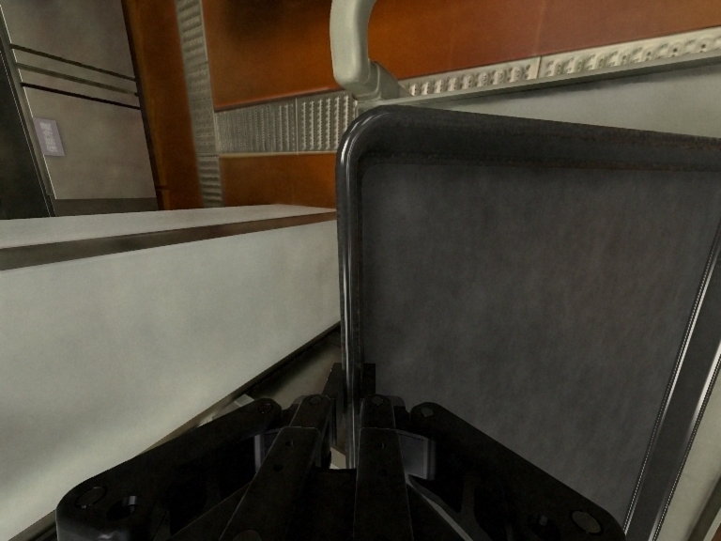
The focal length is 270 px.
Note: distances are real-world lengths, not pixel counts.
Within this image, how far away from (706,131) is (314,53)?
1.62m

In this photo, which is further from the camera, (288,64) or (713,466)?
(288,64)

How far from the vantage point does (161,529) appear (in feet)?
0.22

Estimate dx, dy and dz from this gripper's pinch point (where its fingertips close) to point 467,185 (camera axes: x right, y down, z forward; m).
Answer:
(0.064, -0.110, 0.004)

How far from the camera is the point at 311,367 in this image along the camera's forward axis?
1.35 metres

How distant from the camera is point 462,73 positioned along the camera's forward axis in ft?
3.60

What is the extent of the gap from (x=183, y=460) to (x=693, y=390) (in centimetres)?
46.4

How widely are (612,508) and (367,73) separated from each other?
2.053 feet

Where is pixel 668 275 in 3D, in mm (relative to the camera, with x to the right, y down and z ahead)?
(283, 5, 252)

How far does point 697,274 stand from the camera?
0.882 feet

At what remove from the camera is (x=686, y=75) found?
26.5cm

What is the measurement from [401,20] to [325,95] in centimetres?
46.9

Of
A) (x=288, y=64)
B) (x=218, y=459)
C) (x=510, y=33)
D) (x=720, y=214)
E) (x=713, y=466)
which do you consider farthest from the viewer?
(x=288, y=64)

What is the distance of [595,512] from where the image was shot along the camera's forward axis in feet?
0.20

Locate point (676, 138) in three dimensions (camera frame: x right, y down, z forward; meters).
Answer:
(0.193, -0.080, 0.167)

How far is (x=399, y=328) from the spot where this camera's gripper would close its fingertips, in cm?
3.9

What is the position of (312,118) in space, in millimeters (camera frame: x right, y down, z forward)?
(-266, -834, 1509)

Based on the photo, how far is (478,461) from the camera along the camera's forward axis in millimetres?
78

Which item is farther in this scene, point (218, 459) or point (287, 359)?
point (287, 359)

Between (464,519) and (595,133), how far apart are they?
0.604 feet

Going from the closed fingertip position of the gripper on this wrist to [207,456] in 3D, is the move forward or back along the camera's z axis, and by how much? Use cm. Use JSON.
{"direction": "back", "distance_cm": 6.9}

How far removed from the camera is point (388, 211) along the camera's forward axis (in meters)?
0.14

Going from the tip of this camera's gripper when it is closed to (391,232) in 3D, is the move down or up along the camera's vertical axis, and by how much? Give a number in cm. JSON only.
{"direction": "up", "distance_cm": 8.2}

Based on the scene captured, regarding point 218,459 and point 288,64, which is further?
point 288,64

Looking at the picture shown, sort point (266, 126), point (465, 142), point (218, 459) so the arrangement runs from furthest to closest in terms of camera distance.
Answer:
point (266, 126) > point (465, 142) > point (218, 459)

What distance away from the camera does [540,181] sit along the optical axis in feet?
0.57

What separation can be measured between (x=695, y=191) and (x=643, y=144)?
0.458 ft
